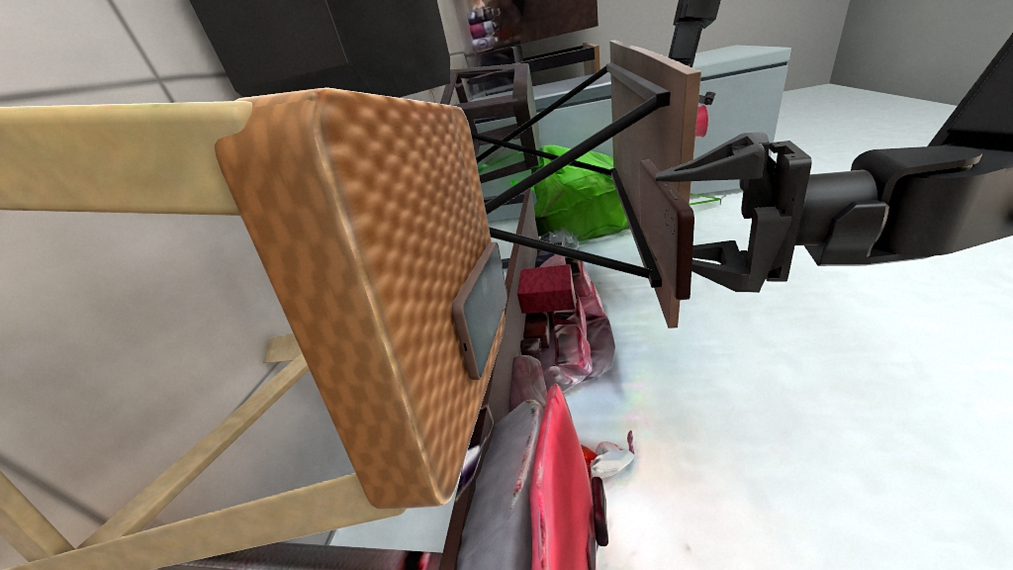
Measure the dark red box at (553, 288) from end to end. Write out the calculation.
Physical size ≈ 13.7 cm
Endpoints: (517, 292), (573, 286)
Size in the image = √((573 − 517)² + (292 − 286)²) = 56 px
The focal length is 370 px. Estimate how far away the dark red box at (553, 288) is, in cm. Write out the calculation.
Distance from the camera = focal length × physical size / size in the image = 370 × 13.7 / 56 = 90.5 cm
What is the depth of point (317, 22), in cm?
53.1
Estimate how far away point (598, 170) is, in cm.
117.1
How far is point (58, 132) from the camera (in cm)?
16.2
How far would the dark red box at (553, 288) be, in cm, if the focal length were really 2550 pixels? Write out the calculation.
Distance from the camera = focal length × physical size / size in the image = 2550 × 13.7 / 56 = 623.8 cm
